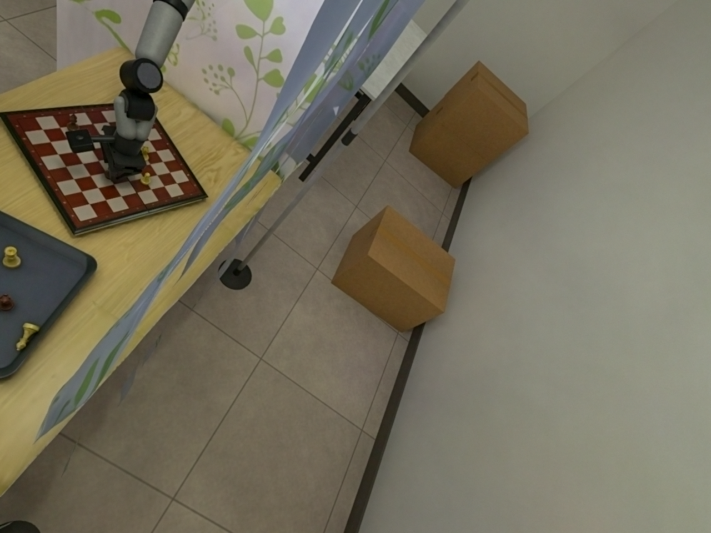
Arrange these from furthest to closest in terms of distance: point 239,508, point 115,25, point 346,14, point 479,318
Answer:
point 479,318 → point 239,508 → point 115,25 → point 346,14

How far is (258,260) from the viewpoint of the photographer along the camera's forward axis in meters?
2.006

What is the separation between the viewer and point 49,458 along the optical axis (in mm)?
1270

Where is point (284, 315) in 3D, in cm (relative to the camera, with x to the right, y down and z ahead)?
(-34.4, 23.9, 195.8)

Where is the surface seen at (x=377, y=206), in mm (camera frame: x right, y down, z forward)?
(147, -405, 2708)

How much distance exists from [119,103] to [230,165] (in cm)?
42.0

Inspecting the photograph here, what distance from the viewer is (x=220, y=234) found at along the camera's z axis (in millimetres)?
1098

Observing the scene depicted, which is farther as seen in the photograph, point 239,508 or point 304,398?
point 304,398

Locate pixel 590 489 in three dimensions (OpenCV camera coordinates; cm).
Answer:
(59.8, 56.8, 102.6)

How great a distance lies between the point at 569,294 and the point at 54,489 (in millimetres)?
1874

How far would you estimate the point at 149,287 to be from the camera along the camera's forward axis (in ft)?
1.806

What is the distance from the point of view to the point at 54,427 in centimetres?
73.5

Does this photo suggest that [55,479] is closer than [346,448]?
Yes

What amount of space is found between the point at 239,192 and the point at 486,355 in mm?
1369

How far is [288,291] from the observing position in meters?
2.029

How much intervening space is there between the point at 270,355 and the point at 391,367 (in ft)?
2.295

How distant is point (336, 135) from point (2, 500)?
190.0 cm

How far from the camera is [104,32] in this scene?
1.200 metres

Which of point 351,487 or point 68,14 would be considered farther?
point 351,487

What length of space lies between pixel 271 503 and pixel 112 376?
771 millimetres

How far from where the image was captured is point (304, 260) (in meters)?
2.169

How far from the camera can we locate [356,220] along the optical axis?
8.305ft

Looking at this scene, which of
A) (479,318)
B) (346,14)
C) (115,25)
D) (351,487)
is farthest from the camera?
(479,318)
